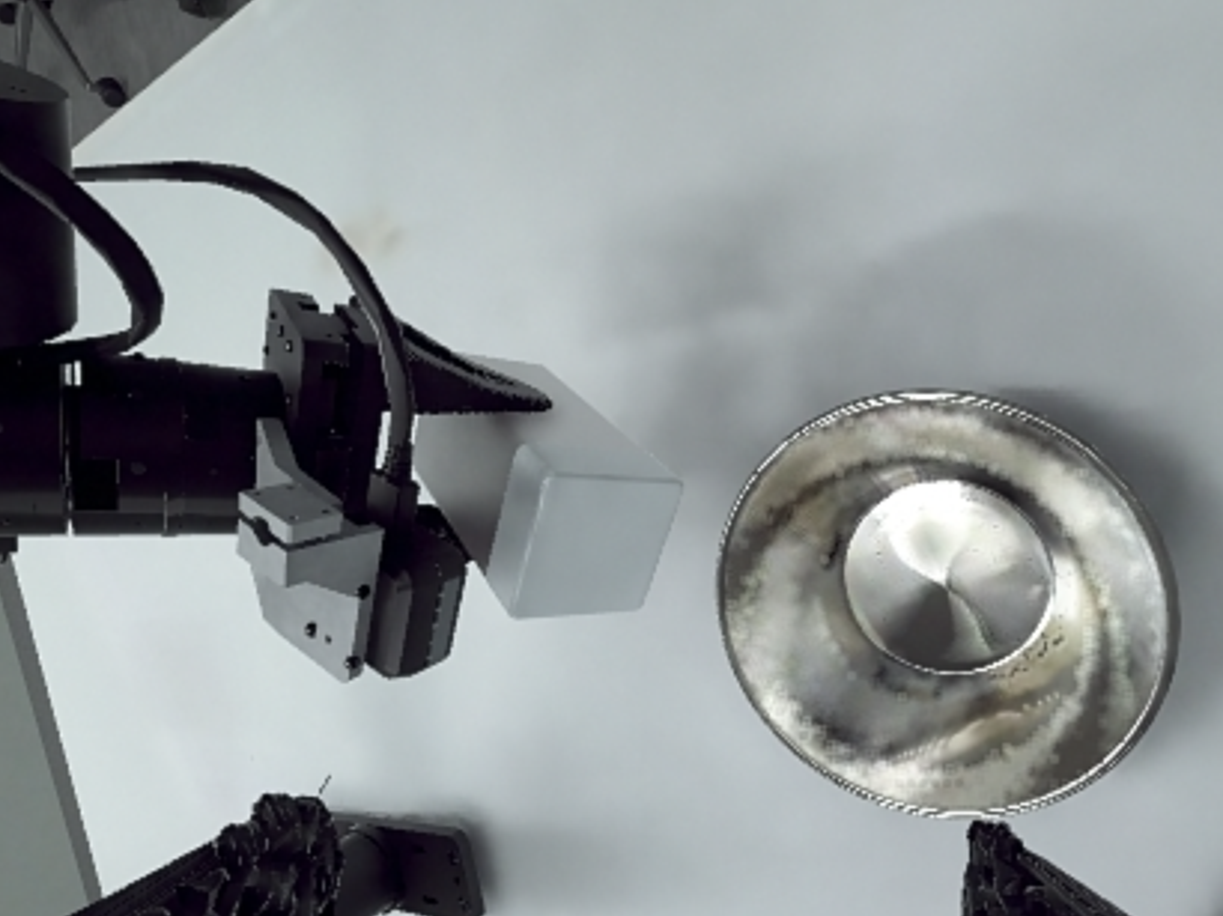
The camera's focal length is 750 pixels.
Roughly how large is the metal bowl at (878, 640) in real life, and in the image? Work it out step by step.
Physical size: about 17.2 cm
Edge pixels: (715, 604), (1180, 604)
Apparent size = 1180 - 715 = 465 px
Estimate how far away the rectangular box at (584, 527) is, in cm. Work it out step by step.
Physical size: about 6.3 cm
Edge pixels: (564, 617), (603, 450)
Apparent size = sqrt((603 - 564)^2 + (617 - 450)^2) = 171 px
Depth = focal length * physical size / apparent size = 750 * 6.3 / 171 = 27.6 cm
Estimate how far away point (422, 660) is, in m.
0.225
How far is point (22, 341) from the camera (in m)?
0.192
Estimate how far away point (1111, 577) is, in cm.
28.9
